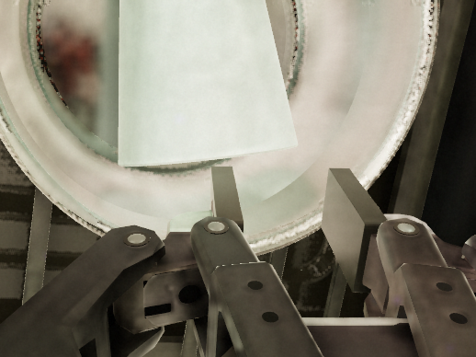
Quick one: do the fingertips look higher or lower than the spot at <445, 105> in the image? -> Lower
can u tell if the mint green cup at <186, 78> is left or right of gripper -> Left
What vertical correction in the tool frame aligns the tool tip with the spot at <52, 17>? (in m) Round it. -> Up: 0.04 metres
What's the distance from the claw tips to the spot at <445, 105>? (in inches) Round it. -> 10 inches
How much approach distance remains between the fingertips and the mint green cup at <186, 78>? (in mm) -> 68 millimetres
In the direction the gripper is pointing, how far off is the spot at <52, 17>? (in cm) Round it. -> 13 centimetres
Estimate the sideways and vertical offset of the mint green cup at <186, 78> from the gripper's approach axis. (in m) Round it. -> Left: 0.03 metres, up: 0.02 metres
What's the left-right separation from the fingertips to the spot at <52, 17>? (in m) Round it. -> Left: 0.10 metres
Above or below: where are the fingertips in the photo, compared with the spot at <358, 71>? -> Below
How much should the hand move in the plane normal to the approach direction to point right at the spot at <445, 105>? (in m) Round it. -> Right: 0.15 metres, down: 0.03 metres
